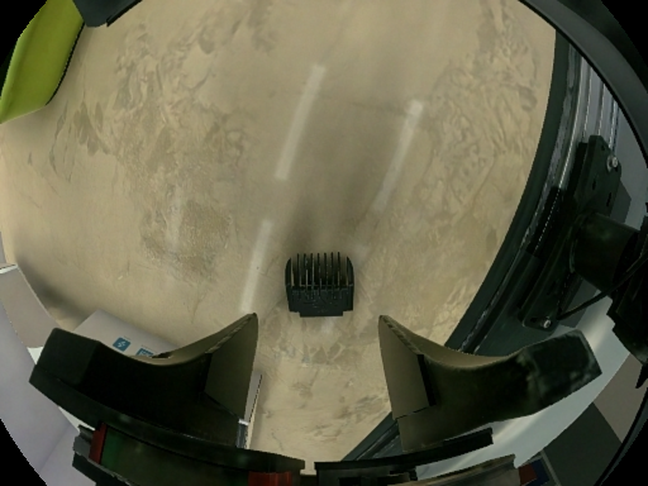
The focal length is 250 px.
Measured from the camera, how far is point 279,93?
0.475ft

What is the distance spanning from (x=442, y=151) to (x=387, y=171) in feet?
0.142

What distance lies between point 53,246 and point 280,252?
0.300 metres

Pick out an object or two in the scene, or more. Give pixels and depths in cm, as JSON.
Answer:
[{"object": "black comb attachment", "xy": [311, 294], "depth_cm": 17.8}]

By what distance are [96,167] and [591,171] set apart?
44.1 cm

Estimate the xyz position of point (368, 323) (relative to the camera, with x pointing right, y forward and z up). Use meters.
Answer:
(0.038, 0.204, -0.068)

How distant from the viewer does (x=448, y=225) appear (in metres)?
0.175

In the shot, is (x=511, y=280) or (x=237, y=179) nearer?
(x=237, y=179)

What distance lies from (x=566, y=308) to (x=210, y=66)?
1.272 feet

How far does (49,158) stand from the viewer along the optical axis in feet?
0.489

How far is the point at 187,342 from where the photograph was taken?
8.54 inches

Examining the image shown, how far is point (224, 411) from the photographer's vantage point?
0.088 metres

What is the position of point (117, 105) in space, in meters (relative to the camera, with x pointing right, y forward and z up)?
(-0.173, 0.140, 0.115)

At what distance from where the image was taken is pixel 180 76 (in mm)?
137

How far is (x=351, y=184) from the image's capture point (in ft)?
0.544

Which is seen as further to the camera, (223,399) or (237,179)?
(237,179)

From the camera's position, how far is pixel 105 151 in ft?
0.501

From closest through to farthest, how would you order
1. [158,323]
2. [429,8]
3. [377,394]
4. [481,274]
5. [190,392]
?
[190,392], [429,8], [481,274], [158,323], [377,394]
